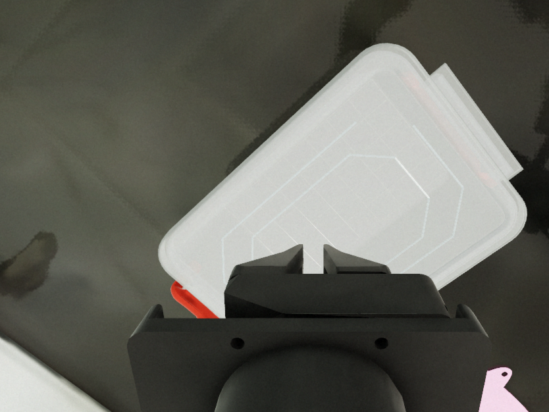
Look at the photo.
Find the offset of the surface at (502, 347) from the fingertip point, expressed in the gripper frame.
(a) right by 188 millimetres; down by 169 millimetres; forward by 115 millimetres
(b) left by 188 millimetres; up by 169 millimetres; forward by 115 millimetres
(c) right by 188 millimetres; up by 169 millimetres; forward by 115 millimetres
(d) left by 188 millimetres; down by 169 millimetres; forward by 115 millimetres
(a) right by 188 millimetres; down by 169 millimetres; forward by 115 millimetres
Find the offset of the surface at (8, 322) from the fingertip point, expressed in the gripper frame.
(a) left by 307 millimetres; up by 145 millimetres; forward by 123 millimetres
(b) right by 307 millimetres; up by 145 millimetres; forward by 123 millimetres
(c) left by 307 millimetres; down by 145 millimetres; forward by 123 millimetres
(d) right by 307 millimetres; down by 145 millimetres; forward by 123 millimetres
(c) left by 307 millimetres; down by 145 millimetres; forward by 123 millimetres
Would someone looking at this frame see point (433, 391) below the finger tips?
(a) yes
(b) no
(a) yes
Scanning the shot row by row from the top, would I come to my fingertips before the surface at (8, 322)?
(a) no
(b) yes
(b) yes
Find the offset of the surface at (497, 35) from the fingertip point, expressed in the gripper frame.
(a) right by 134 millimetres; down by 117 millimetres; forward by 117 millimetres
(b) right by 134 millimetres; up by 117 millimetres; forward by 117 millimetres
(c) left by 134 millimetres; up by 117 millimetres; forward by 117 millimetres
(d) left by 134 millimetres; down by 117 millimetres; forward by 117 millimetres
(b) right by 134 millimetres; up by 117 millimetres; forward by 117 millimetres
